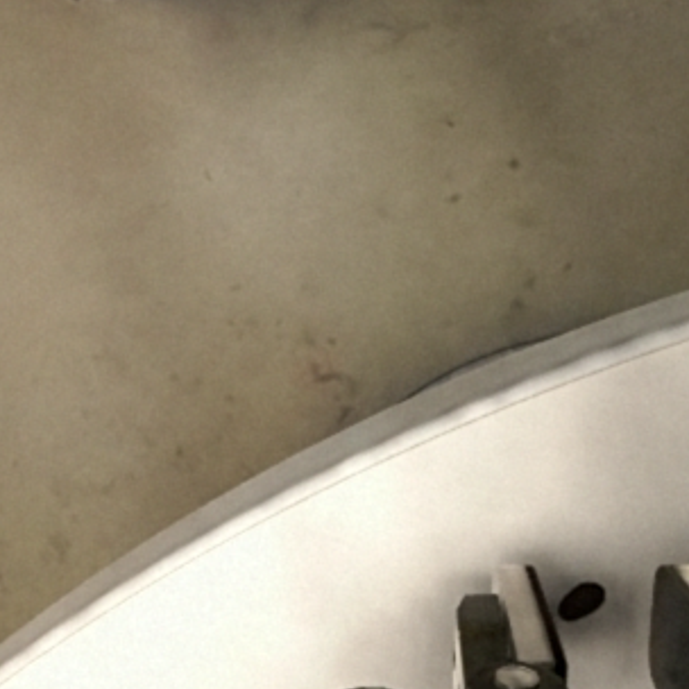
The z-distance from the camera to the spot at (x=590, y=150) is 87.4 cm.
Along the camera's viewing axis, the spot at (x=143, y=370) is 92.8 cm out.
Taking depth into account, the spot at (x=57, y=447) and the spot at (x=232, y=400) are 17.9 cm apart.
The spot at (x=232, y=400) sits 92.9 cm from the camera.
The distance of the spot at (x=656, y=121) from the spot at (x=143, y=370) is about 51.3 cm.
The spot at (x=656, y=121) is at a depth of 86.8 cm.
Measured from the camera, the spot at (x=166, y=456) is 94.2 cm away.
